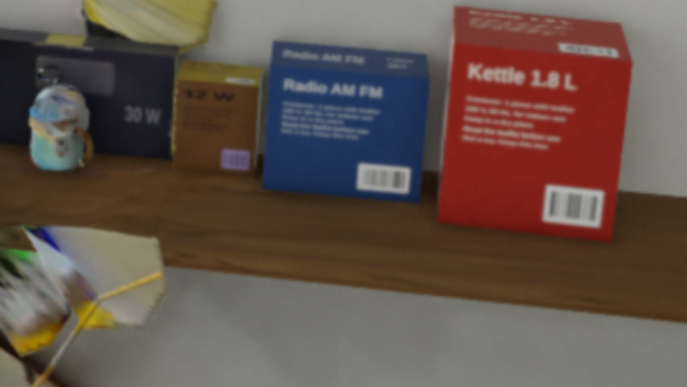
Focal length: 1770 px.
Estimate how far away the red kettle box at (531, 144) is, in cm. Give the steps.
True size ≈ 24.2 cm
Opposite edges: (522, 231), (545, 15)
Apparent size = √((545 − 522)² + (231 − 15)²) = 217 px
Depth = focal length × true size / apparent size = 1770 × 24.2 / 217 = 197.4 cm
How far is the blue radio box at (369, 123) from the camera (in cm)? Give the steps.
True size ≈ 17.7 cm
Opposite edges: (267, 114), (425, 129)
Apparent size = √((425 − 267)² + (129 − 114)²) = 159 px
Depth = focal length × true size / apparent size = 1770 × 17.7 / 159 = 197.0 cm
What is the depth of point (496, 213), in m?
1.94
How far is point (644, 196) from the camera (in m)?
2.07
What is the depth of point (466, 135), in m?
1.92
